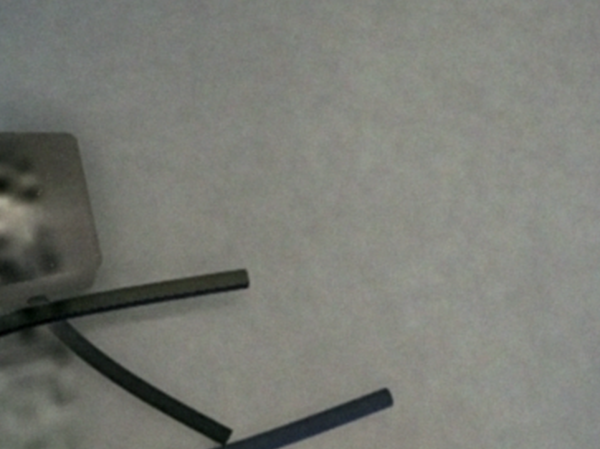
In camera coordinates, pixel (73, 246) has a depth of 542 millimetres.
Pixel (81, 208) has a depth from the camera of 548 millimetres.
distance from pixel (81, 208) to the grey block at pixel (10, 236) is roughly 27 millimetres
